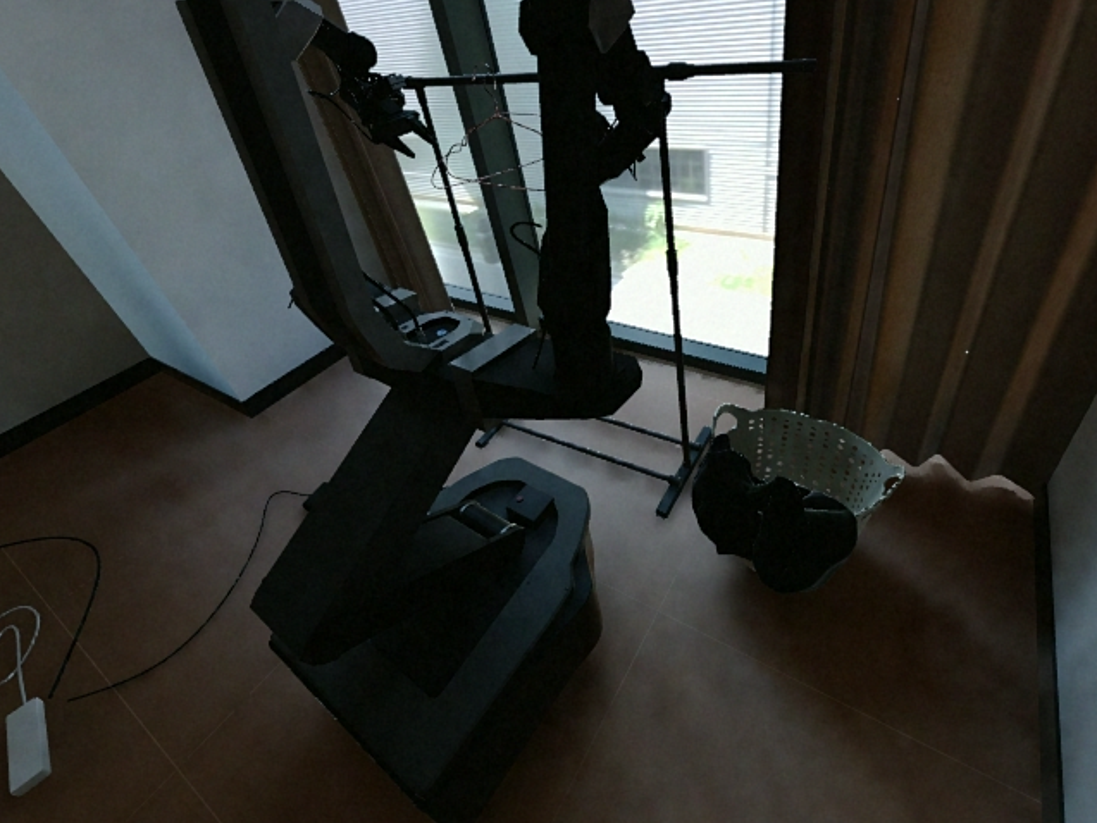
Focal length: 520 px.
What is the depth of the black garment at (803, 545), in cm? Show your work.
Actual span ≈ 21.1 cm
Opposite edges: (795, 482), (810, 590)
Span in the image = √((810 − 795)² + (590 − 482)²) = 109 px
Depth = focal length × actual span ÷ span in the image = 520 × 21.1 ÷ 109 = 100.7 cm
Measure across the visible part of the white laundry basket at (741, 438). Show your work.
Actual span ≈ 41.5 cm
Opposite edges: (719, 406), (886, 500)
Span in the image = √((886 − 719)² + (500 − 406)²) = 192 px
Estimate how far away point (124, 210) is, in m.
1.62
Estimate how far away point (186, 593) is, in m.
1.46
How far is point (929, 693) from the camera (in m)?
1.07
